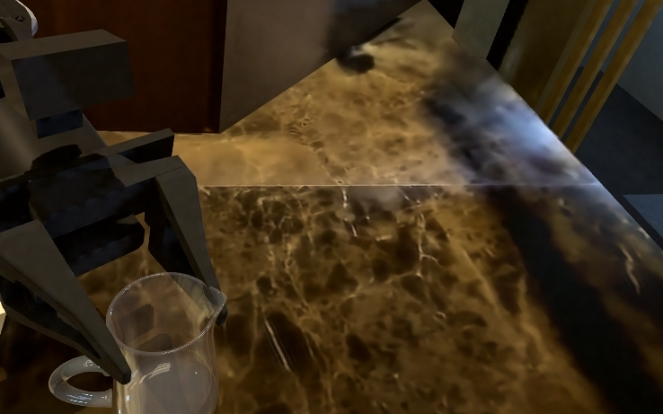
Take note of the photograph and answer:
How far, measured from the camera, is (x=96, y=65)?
21.1 centimetres

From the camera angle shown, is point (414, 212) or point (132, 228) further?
point (414, 212)

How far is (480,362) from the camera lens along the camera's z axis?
41.0 centimetres

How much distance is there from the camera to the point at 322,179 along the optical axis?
54.8 centimetres

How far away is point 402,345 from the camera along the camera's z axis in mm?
410

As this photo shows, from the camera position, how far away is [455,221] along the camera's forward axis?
537 millimetres

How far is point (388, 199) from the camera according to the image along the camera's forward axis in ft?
1.782

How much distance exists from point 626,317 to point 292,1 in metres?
0.496

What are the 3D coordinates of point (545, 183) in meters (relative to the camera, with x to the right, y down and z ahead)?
(0.277, -0.030, 0.626)

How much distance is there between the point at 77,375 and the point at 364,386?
0.191 meters

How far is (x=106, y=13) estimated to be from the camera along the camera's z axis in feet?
1.521

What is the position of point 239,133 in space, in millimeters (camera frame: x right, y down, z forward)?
(-103, -84, 582)

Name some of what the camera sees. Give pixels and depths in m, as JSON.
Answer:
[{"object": "clear glass container", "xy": [181, 356], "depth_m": 0.242}]

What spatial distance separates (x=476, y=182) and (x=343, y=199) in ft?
0.586

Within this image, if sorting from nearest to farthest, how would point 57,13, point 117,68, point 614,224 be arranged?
point 117,68, point 57,13, point 614,224

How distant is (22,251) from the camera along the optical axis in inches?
8.87

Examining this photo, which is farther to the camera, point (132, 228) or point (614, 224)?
point (614, 224)

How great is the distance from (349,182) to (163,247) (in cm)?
28.3
